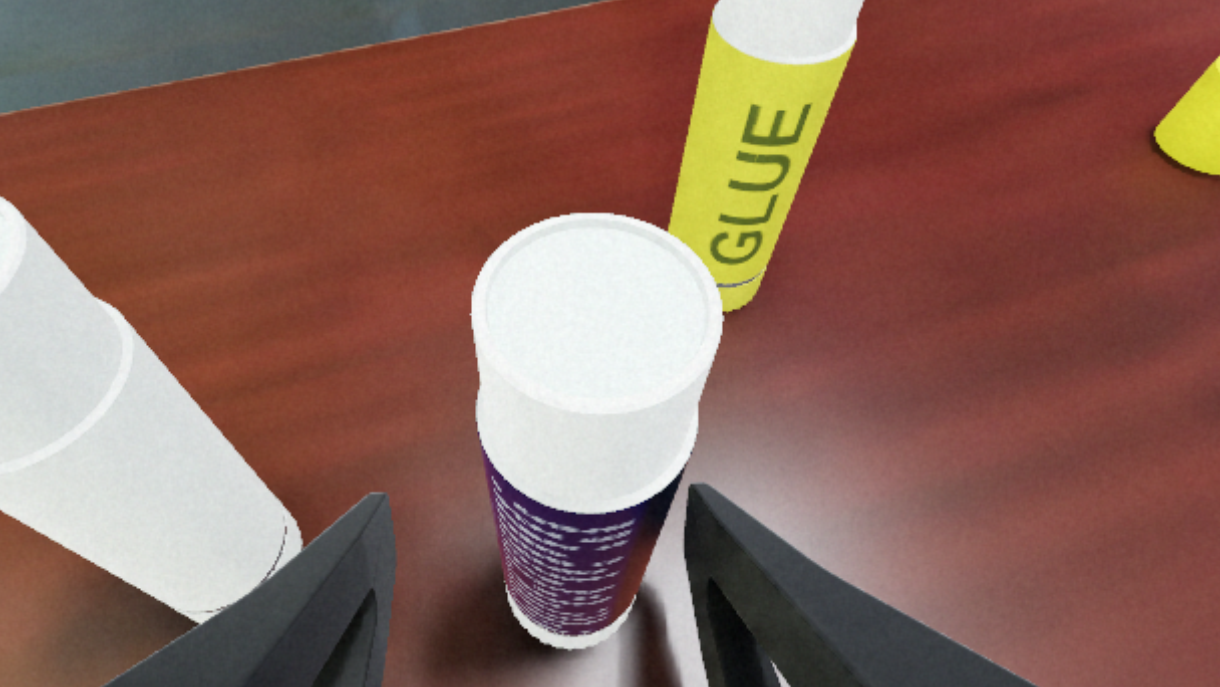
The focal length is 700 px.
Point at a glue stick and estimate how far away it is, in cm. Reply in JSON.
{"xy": [637, 302], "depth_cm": 6.3}
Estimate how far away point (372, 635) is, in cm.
9.8
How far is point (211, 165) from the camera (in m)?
0.203
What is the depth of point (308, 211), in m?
0.192
